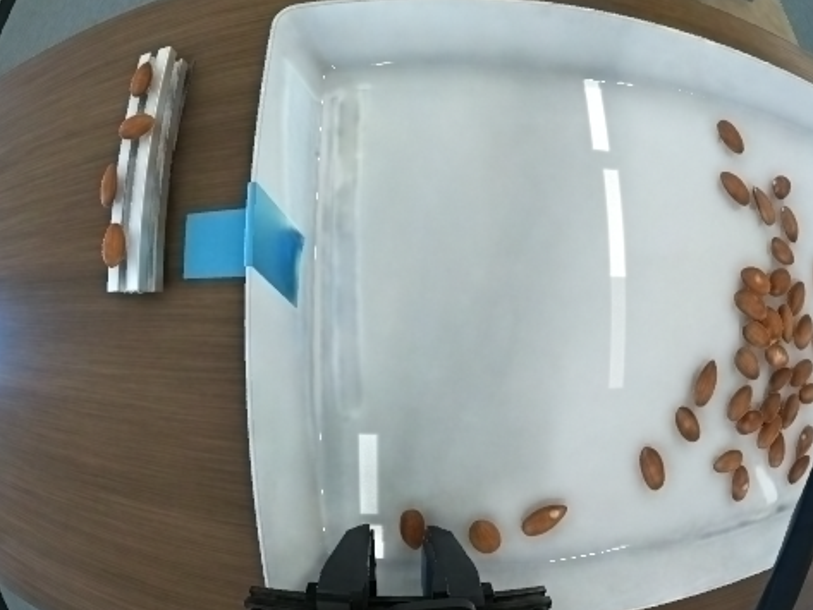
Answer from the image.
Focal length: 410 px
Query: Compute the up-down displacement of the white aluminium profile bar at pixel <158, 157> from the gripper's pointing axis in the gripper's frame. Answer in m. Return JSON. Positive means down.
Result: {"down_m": -0.170}
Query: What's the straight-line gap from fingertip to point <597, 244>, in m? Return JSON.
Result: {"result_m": 0.150}
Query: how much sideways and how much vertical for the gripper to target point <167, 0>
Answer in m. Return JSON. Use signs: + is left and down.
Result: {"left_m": 0.141, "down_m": -0.288}
